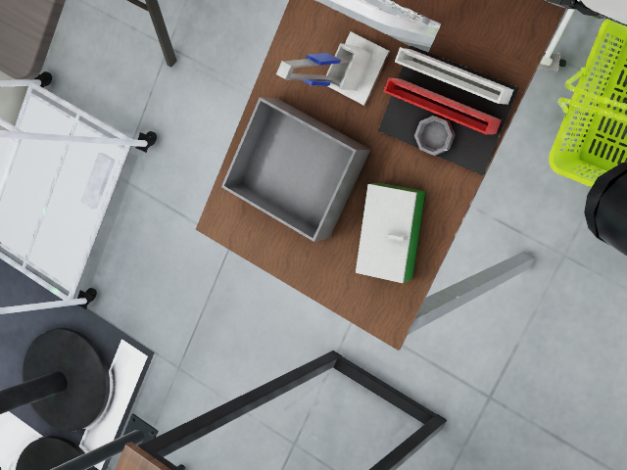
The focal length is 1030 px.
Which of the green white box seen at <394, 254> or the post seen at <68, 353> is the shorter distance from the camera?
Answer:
Of the green white box seen at <394, 254> and the post seen at <68, 353>, the one in front from the camera's view is the green white box.
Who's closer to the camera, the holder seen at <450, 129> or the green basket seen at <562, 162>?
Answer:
The nearer to the camera, of the holder seen at <450, 129> and the green basket seen at <562, 162>, is the holder.
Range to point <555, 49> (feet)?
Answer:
The distance from the camera to point <555, 49> is 7.7ft.
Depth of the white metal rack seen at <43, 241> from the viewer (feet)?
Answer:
Relative to the camera, the white metal rack seen at <43, 241> sits at a depth of 9.4ft.
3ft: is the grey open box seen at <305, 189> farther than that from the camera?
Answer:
yes
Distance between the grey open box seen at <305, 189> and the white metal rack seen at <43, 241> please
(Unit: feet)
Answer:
The direct distance between the grey open box seen at <305, 189> and the white metal rack seen at <43, 241> works out to 4.8ft.
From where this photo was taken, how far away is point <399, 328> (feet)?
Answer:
The picture puts point <399, 328> at a depth of 5.2ft.
